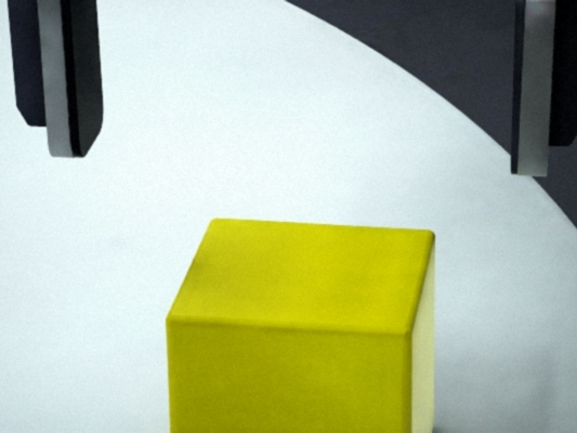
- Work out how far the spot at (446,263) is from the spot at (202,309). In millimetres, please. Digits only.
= 145
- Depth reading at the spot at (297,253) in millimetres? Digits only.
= 485
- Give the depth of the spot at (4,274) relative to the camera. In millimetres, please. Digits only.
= 596
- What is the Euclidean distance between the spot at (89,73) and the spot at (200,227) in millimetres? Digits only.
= 156
